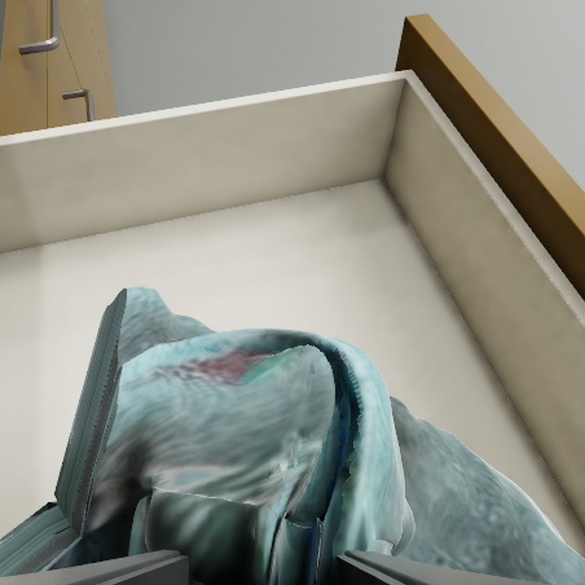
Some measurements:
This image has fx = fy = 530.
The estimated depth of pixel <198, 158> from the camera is 38.5 centimetres.
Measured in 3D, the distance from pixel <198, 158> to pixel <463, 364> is 23.7 centimetres.
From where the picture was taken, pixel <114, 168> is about 37.2 centimetres away.
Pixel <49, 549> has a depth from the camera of 11.0 centimetres.
